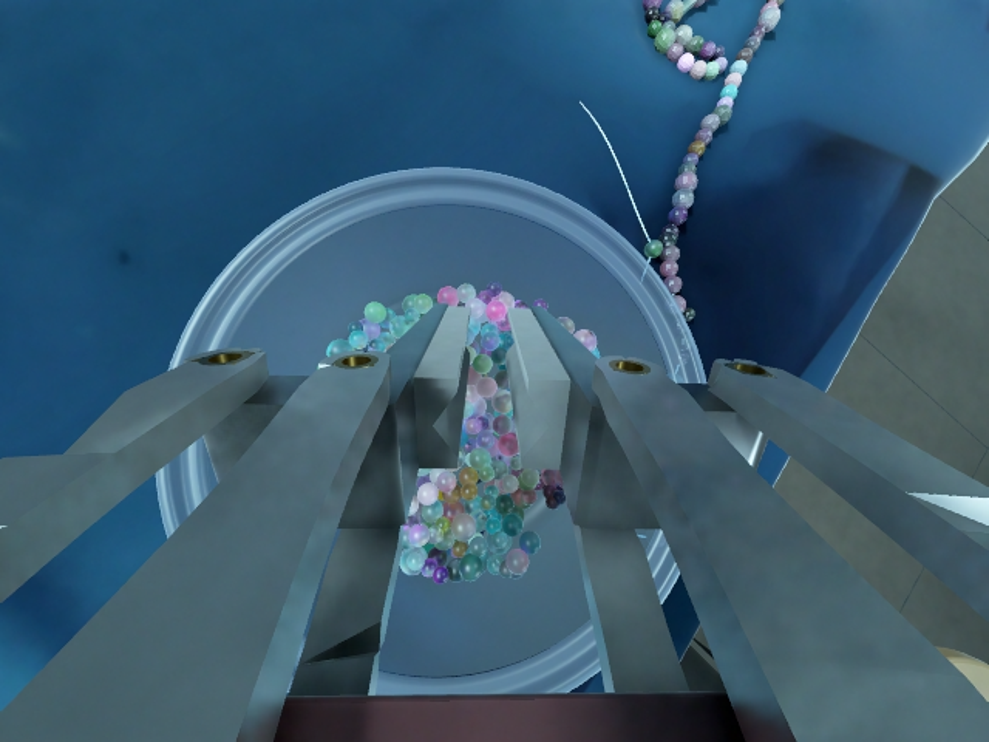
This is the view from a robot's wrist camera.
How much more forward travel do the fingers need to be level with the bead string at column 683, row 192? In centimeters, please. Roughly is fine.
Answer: 7 centimeters.
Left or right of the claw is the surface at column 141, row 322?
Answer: For the surface at column 141, row 322, it's left.
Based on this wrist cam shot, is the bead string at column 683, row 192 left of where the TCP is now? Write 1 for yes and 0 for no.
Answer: 0
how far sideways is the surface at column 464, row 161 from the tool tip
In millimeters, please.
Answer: From here, 11 millimeters left.
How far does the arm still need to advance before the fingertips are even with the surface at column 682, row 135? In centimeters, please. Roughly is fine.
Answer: Close to 10 centimeters.
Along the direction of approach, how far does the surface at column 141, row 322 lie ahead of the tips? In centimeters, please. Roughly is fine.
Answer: Something like 3 centimeters.
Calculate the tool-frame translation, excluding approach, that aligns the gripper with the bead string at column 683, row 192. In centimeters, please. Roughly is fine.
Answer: Move 10 centimeters right and 5 centimeters up.
